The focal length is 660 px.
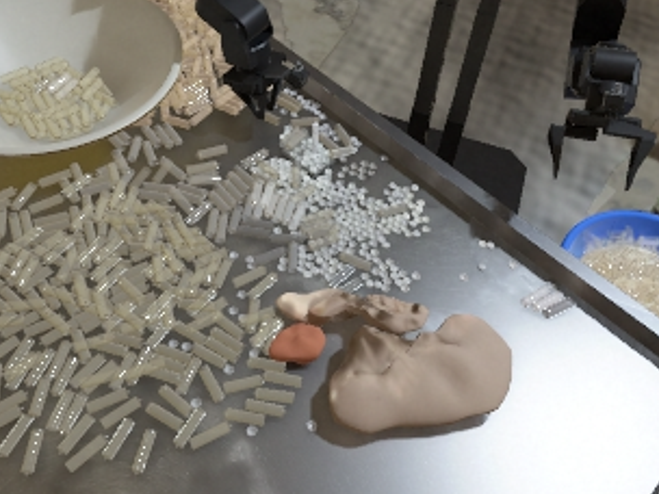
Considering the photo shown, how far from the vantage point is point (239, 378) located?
888 mm

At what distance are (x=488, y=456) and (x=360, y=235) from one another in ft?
1.222

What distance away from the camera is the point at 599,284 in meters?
0.965

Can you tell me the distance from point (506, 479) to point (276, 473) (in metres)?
0.283

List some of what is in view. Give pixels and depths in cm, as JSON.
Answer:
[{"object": "translucent vial", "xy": [3, 321], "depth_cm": 88.4}]

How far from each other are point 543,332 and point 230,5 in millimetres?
677

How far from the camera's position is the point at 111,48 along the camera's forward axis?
119.6 centimetres

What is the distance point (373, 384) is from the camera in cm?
84.2

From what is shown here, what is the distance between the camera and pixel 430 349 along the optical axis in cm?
86.6

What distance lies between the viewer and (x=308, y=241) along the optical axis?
102.1 cm

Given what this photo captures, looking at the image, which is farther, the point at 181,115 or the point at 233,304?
the point at 181,115

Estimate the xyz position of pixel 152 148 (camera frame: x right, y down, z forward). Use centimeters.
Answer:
(-29.8, -16.8, 112.0)

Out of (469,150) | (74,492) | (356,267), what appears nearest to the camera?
(74,492)

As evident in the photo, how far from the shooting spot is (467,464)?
838 mm

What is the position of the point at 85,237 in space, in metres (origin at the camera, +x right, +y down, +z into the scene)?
(-0.365, -0.016, 1.005)

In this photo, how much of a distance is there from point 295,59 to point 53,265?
0.565m

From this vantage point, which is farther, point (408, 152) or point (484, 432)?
point (408, 152)

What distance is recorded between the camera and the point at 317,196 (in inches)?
42.43
